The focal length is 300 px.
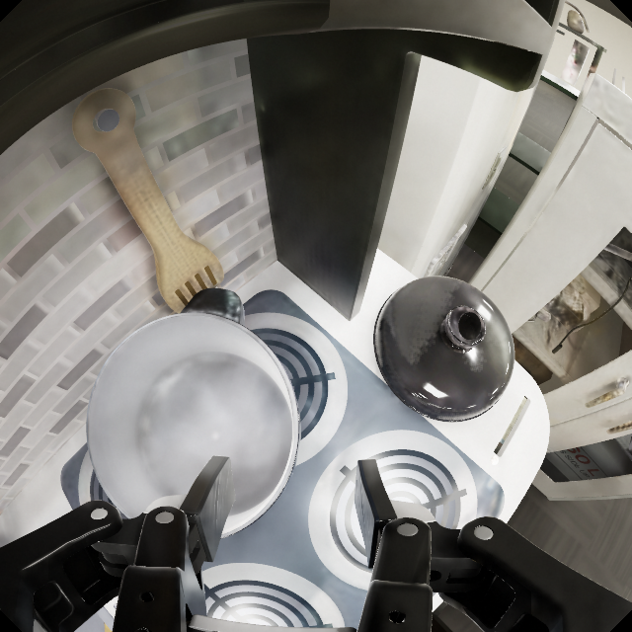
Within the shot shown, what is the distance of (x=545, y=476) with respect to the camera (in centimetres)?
74.1

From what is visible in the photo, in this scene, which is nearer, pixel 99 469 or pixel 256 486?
pixel 99 469

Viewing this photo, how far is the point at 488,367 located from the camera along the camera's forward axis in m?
0.184

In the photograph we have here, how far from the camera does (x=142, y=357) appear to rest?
16.9 cm

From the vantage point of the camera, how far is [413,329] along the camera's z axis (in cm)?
19.8

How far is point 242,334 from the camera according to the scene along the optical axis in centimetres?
16.0

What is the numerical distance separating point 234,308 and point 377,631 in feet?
0.522

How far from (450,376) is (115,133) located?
226 millimetres

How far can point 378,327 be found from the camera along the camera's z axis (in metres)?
0.210

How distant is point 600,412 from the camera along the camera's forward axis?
43.6 cm

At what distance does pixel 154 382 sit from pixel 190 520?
5.98 inches

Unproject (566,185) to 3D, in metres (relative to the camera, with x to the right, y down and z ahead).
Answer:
(0.360, -0.188, 0.290)

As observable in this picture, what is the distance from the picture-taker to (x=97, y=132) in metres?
0.077

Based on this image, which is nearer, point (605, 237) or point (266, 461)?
point (266, 461)

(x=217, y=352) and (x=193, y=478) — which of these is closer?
(x=193, y=478)

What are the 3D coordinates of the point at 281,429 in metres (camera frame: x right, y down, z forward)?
(-0.022, 0.074, 0.184)

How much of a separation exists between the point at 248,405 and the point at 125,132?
173 mm
